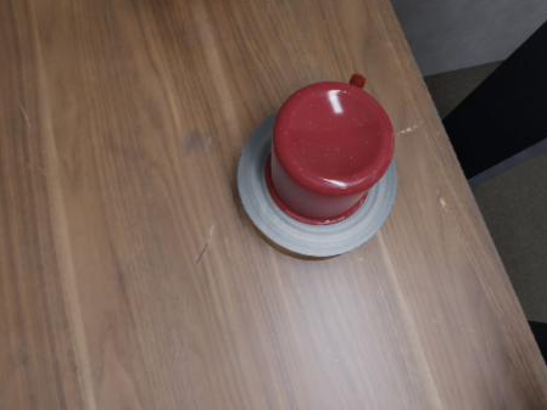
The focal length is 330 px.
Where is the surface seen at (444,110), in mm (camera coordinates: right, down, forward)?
(705, -391, 1319)

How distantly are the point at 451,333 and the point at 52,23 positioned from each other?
1.685ft

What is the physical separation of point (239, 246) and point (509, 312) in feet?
0.880

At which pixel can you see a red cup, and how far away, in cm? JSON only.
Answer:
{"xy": [323, 142], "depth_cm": 20.7}

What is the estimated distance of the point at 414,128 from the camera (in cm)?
35.1

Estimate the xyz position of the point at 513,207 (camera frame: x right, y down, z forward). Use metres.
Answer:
(0.933, 0.010, 1.226)

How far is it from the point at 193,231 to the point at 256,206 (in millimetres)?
79

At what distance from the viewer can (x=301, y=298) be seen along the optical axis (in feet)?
1.014

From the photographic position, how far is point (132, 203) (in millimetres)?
329

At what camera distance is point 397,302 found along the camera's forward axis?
1.013 feet

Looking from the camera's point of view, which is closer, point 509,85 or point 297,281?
point 297,281

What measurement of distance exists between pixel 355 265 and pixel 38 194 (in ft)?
1.000

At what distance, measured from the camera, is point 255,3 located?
0.384 meters

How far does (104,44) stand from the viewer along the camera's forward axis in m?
0.368

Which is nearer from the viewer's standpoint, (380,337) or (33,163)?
(380,337)

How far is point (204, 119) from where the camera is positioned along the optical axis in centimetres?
35.0

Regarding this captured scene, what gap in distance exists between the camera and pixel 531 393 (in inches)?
11.43
